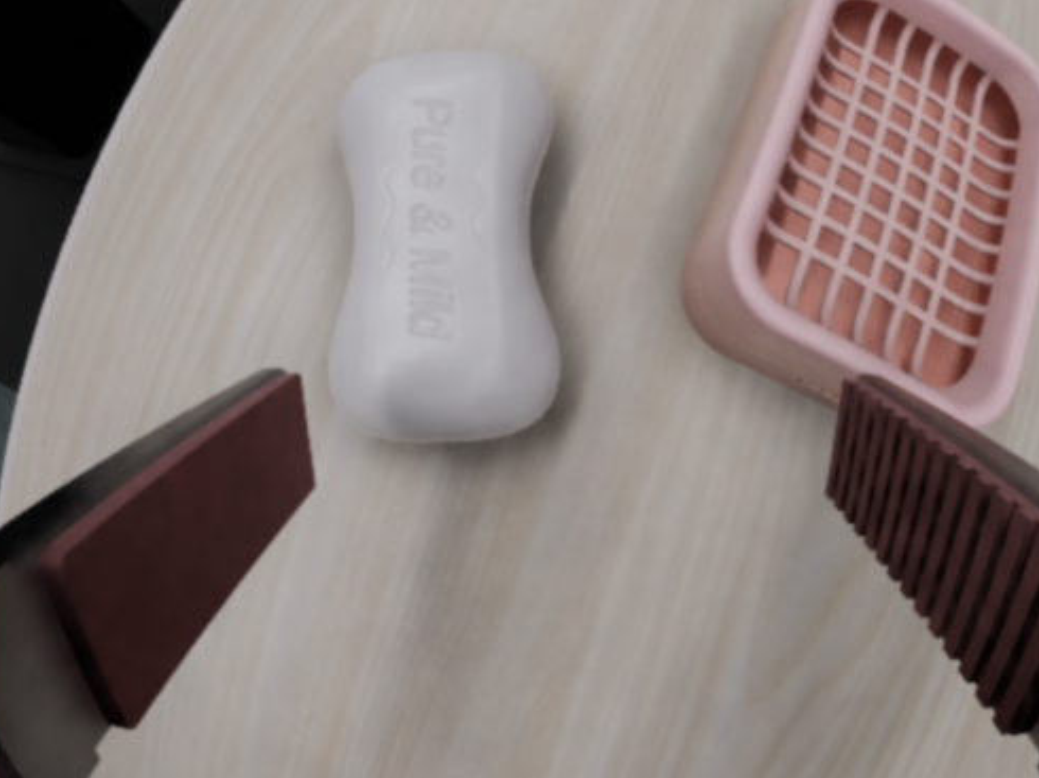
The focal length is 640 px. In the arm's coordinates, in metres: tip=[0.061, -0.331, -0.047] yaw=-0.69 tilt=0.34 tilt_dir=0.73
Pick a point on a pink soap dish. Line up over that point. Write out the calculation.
Pink soap dish: pixel (883, 204)
Spot straight below the gripper: (558, 410)
Error right in the image: about 0.091 m
Error up in the image: about 0.061 m
Image right, in the arm's axes = (cos(yaw), sin(yaw)) = (cos(-0.69), sin(-0.69)) = (0.771, -0.637)
Image up, in the arm's axes = (-sin(yaw), cos(yaw)) = (0.637, 0.771)
Move = error right * image right + error up * image up = 0.091 * (0.771, -0.637) + 0.061 * (0.637, 0.771) = (0.109, -0.011) m
Target = tip + move = (0.061, -0.331) + (0.109, -0.011) = (0.170, -0.342) m
Length of the move = sqrt(0.109^2 + (-0.011)^2) = 0.110 m
Lined up to begin with (within 0.02 m)? 0.110 >= 0.02, so no
